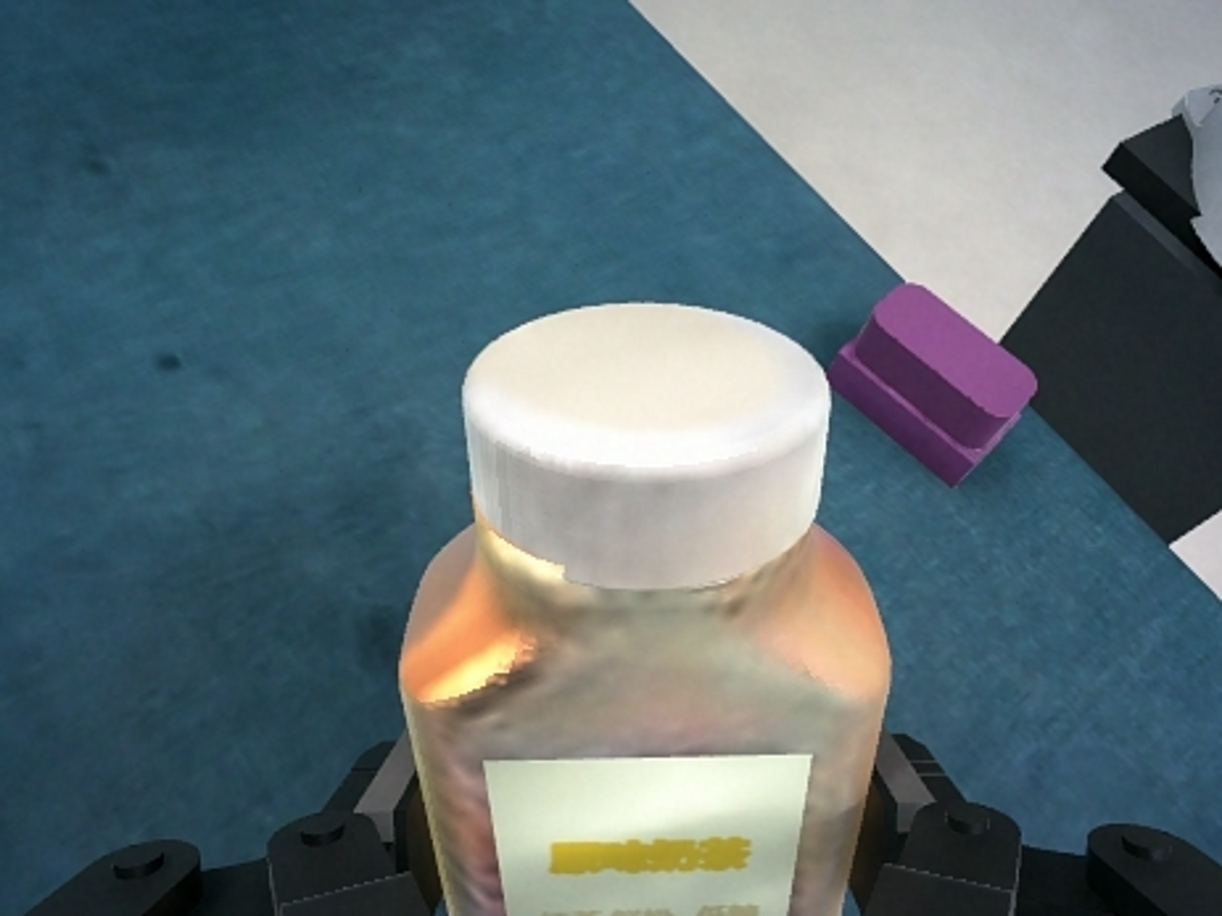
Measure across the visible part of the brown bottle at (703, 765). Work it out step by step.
True span ≈ 5.7 cm
Opposite edges: (411, 743), (870, 779)
Span in pixels = √((870 - 411)² + (779 - 743)²) = 460 px
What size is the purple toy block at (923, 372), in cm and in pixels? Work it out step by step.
True span ≈ 5.9 cm
Opposite edges: (865, 324), (1001, 437)
Span in pixels = √((1001 - 865)² + (437 - 324)²) = 177 px
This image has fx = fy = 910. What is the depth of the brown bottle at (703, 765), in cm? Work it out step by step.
Depth = focal length · true span / span in pixels = 910 · 5.7 / 460 = 11.3 cm
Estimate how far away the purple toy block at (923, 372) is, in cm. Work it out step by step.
Depth = focal length · true span / span in pixels = 910 · 5.9 / 177 = 30.3 cm
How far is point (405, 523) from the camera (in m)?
0.287
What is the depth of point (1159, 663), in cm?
30.5
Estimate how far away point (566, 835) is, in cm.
11.6
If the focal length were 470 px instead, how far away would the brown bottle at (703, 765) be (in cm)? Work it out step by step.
Depth = focal length · true span / span in pixels = 470 · 5.7 / 460 = 5.8 cm
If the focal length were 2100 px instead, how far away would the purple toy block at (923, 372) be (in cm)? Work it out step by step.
Depth = focal length · true span / span in pixels = 2100 · 5.9 / 177 = 70.0 cm
